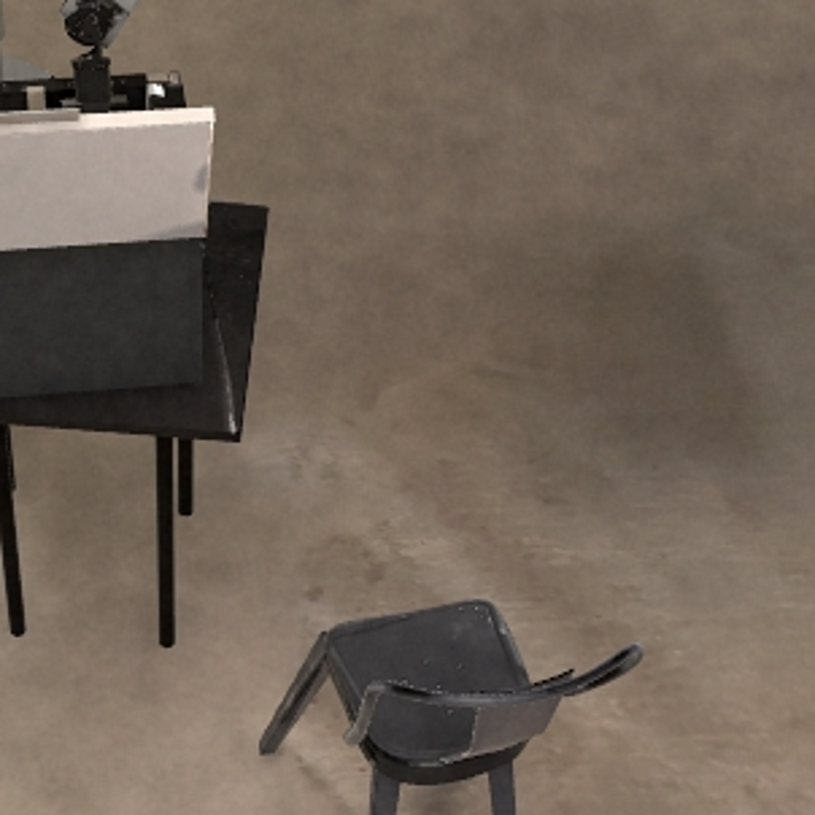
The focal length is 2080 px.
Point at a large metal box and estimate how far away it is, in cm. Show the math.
Position in the image: (36, 222)
Opposite edges: (24, 80), (47, 393)
Size in the image = √((47 − 24)² + (393 − 80)²) = 314 px
Physical size ≈ 50.6 cm
Depth = focal length × physical size / size in the image = 2080 × 50.6 / 314 = 335.2 cm
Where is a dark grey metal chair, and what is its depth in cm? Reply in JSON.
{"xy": [422, 732], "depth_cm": 341.9}
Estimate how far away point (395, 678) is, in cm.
348.8
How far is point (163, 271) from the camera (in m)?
3.279
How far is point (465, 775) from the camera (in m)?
3.418
